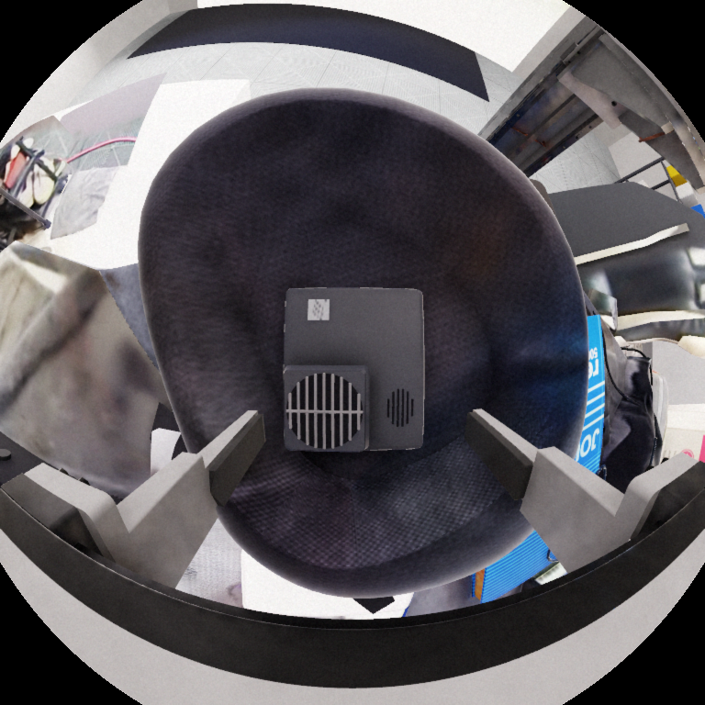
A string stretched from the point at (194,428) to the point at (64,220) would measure 1546 millimeters.
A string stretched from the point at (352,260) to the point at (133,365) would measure 176 millimeters.
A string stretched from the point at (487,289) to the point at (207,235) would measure 183 millimeters.
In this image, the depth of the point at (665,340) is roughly 513 millimeters.
